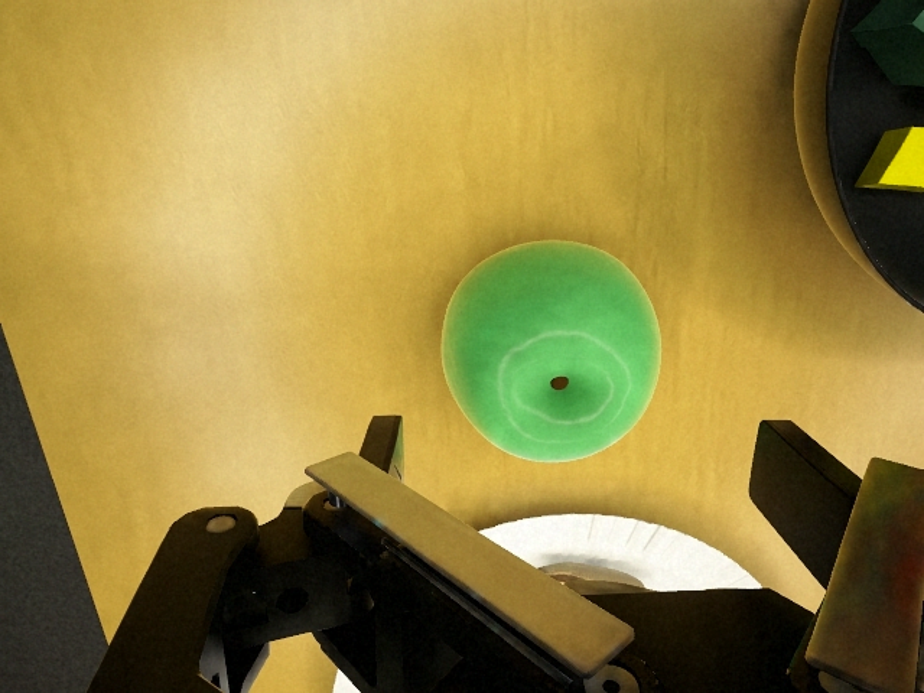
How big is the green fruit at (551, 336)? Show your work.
True size ≈ 7.5 cm
Edges: (551, 239), (551, 461)
Apparent size = 461 - 239 = 222 px
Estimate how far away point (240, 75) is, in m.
0.239
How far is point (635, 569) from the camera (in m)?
0.299
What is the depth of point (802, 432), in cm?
14.5
